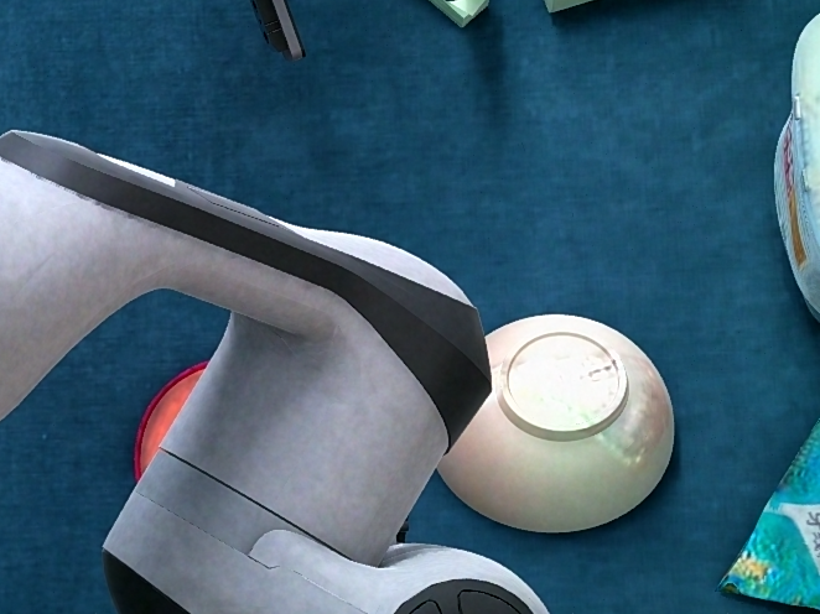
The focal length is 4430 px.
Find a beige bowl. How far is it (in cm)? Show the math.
Location: (554, 472)
Edges: (527, 530), (605, 325)
Size in the image = sqrt((605 - 527)^2 + (530 - 325)^2) = 219 px
Real size ≈ 10.6 cm
Depth = focal length * real size / size in the image = 4430 * 10.6 / 219 = 214.4 cm
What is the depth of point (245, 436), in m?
1.665
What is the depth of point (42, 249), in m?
1.531
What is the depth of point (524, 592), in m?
1.645
